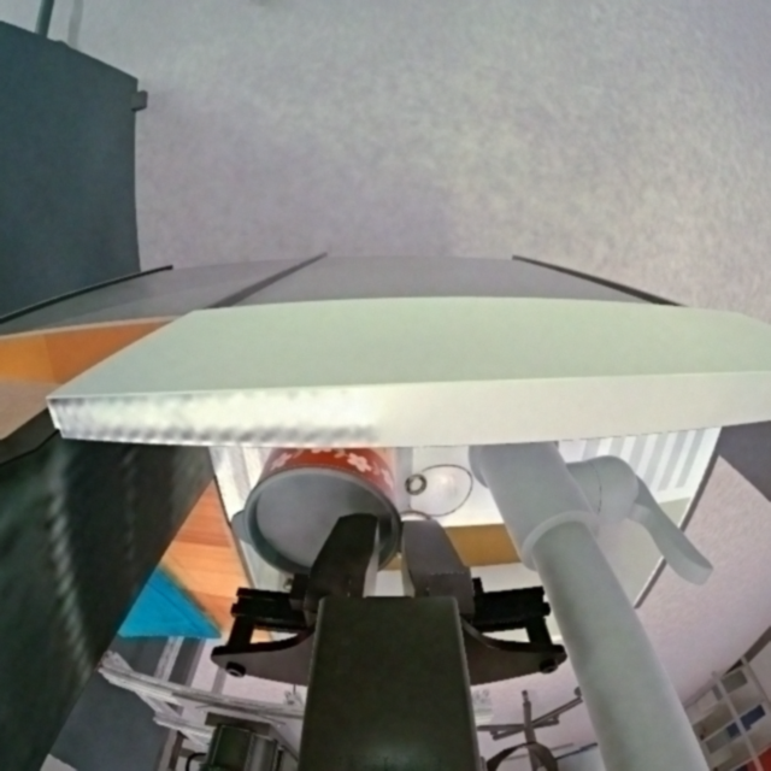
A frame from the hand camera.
Right or left: which way to slide the gripper toward the metal rings at (408, 480)?
A. right
B. left
A
Advance the TCP 0.04 meters along its approach direction: would it remain short of the metal rings at (408, 480)?
A. No
B. Yes
B
